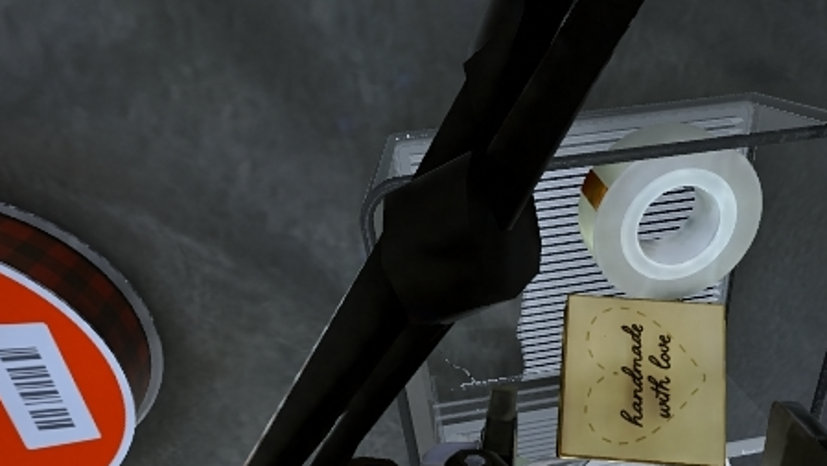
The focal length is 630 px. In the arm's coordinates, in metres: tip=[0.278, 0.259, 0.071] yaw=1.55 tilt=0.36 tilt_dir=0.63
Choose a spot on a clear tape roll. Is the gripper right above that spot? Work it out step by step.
Clear tape roll: at (656, 275)
Where the gripper would land: (600, 345)
Gap right in the image: about 0.020 m
Gap up in the image: about 0.018 m
Image right, in the arm's axes = (cos(yaw), sin(yaw)) = (cos(1.55), sin(1.55)) = (0.021, 1.000)
Image up, in the arm's axes = (-sin(yaw), cos(yaw)) = (-1.000, 0.021)
Move = gap right * image right + gap up * image up = 0.020 * (0.021, 1.000) + 0.018 * (-1.000, 0.021) = (-0.018, 0.020) m
Target = tip + move = (0.278, 0.259) + (-0.018, 0.020) = (0.260, 0.279) m
Length of the move = sqrt((-0.018)^2 + 0.020^2) = 0.027 m
Lined up (within 0.02 m)? 0.027 >= 0.02, so no
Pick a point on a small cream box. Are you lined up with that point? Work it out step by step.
Small cream box: at (632, 393)
Where the gripper would land: (600, 345)
Gap right in the image: about 0.008 m
Gap up in the image: about -0.011 m
Image right, in the arm's axes = (cos(yaw), sin(yaw)) = (cos(1.55), sin(1.55)) = (0.021, 1.000)
Image up, in the arm's axes = (-sin(yaw), cos(yaw)) = (-1.000, 0.021)
Move = gap right * image right + gap up * image up = 0.008 * (0.021, 1.000) + (-0.011) * (-1.000, 0.021) = (0.011, 0.008) m
Target = tip + move = (0.278, 0.259) + (0.011, 0.008) = (0.289, 0.267) m
Length of the move = sqrt(0.011^2 + 0.008^2) = 0.014 m
Lined up (within 0.02 m)? 0.014 < 0.02, so yes
